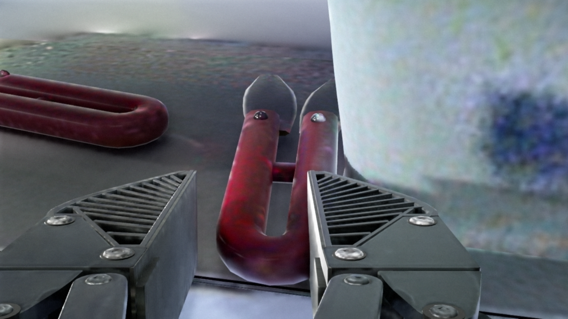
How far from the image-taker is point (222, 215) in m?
0.17

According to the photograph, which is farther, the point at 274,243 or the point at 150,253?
the point at 274,243

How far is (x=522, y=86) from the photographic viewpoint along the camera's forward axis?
16.2 centimetres

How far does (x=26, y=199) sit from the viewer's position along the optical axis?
0.21 meters

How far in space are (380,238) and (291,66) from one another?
21.3 centimetres

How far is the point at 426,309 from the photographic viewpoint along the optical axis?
8.6 cm

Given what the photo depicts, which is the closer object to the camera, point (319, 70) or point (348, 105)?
point (348, 105)

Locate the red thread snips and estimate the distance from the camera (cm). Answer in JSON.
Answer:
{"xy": [255, 254], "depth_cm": 15.6}

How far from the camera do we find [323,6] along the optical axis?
418mm

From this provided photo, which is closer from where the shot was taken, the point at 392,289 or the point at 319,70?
the point at 392,289

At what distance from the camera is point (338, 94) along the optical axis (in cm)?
18.9

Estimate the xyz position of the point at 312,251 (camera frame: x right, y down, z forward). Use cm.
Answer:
(0.6, 2.0, 14.5)

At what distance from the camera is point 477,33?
6.20 inches

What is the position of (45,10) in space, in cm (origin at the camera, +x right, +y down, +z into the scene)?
(-15.0, -9.3, 41.1)

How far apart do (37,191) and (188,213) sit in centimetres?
8.7

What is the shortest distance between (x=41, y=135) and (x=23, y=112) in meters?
0.01

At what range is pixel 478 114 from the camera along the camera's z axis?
0.553 ft

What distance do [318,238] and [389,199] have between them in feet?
0.09
